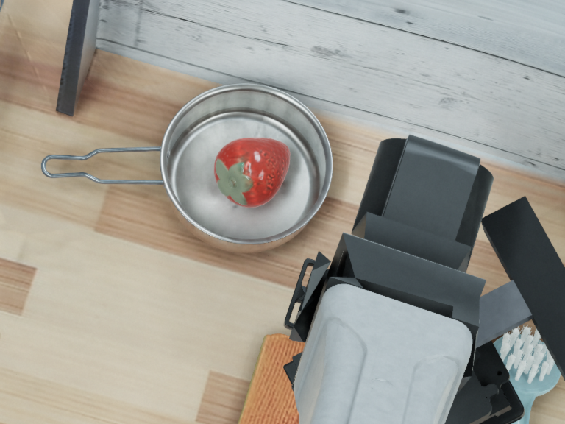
Q1. i need the depth for the point at [551, 336]
Report lengths in m. No need to be exact.
A1. 1.1m.

Q2. depth of the red strawberry at [259, 182]
Report lengths in m. No need to be exact.
A2. Maybe 1.3m.

Q3. Which is farther out, the point at [419, 349] or the point at [7, 115]?
A3. Looks like the point at [7, 115].

Q4. what's the real distance the point at [396, 235] to the silver metal pan at [191, 186]
Report lengths in m. No need to be exact.
A4. That's roughly 0.3m.

Q5. The silver metal pan at [191, 186] — depth, in m? No need to be exact.
A5. Estimated at 1.3m.

Q6. How far from the camera would you say the point at [167, 176] is, in m? No need to be exact.
A6. Looks like 1.3m.

Q7. The point at [563, 234] closer than 0.8m to the lens? Answer yes or no.
A7. No

